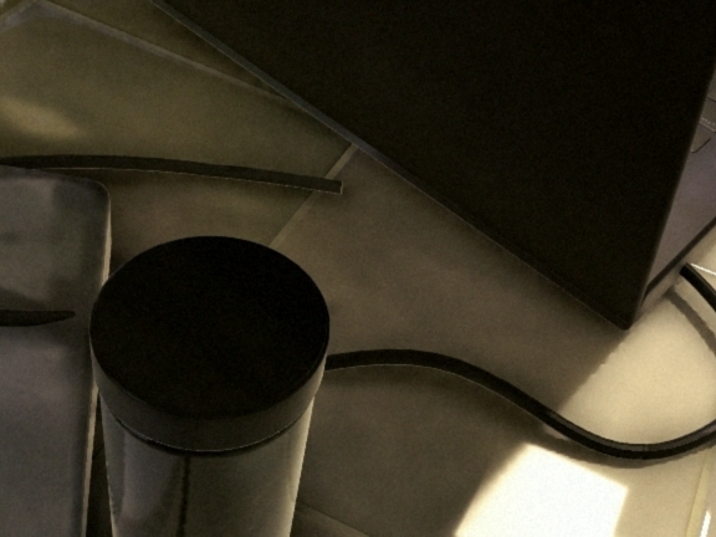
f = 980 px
### So how far away from us is the point at x=197, y=230 in this picture? Give it in metres. Roughly is fine.
approximately 0.33m

### Estimate the camera's range to the black cord at x=323, y=184. Give it in metres. Roughly is fine.
approximately 0.34m

### Report the depth value at the point at x=430, y=55. Give it in metres. Roughly is fine.
approximately 0.28m

